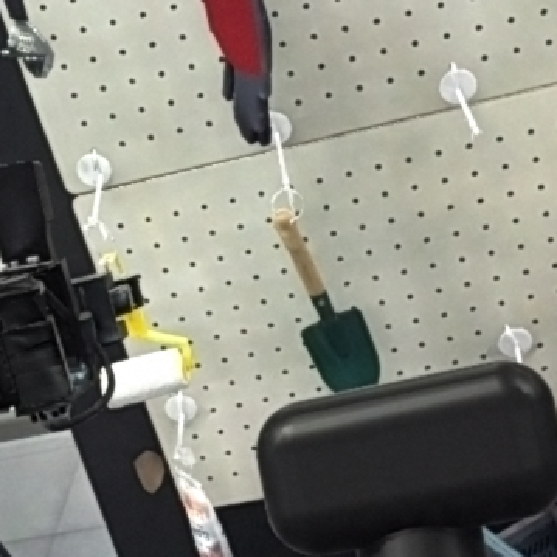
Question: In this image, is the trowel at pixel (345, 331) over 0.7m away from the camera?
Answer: Yes

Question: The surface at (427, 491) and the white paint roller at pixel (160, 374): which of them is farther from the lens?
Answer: My answer is the white paint roller at pixel (160, 374).

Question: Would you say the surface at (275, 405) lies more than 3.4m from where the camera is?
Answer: No

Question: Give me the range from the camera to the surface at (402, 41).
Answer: The camera is 1.171m from the surface at (402, 41).

